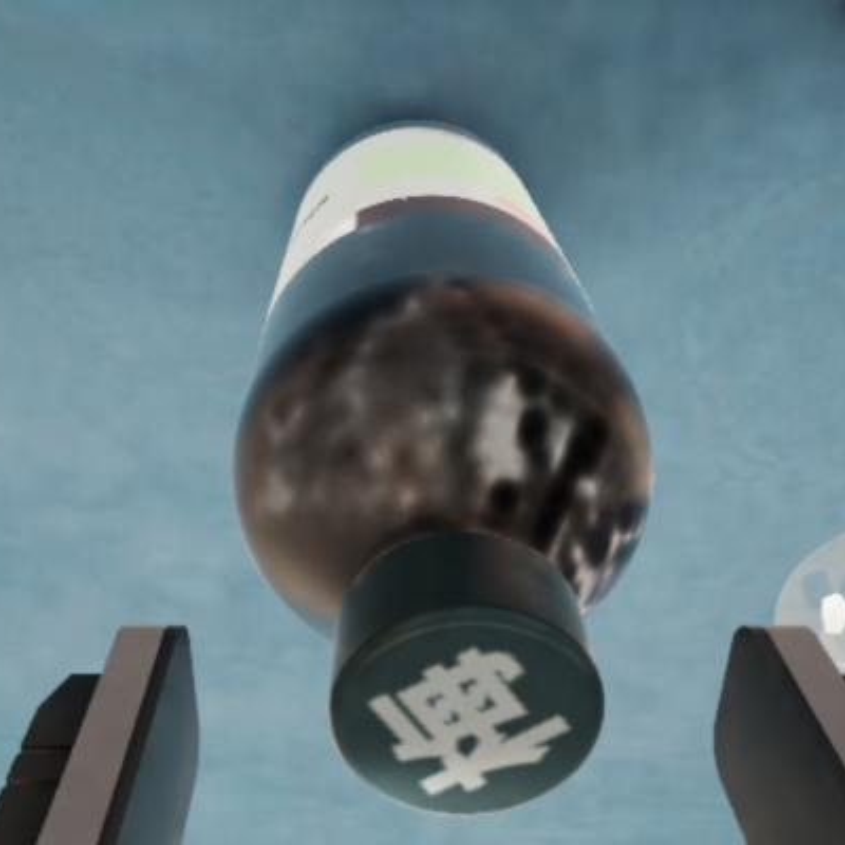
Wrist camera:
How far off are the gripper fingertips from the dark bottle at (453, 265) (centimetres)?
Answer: 6.1 cm
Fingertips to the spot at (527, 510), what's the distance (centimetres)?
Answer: 2.4 cm
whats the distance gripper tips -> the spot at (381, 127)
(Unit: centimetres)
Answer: 17.5 cm
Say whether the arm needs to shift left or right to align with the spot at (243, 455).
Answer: Left
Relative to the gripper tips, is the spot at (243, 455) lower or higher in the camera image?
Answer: Higher
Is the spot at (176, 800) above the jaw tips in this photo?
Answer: No
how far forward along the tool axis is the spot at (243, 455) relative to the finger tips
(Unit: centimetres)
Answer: 3.6 cm
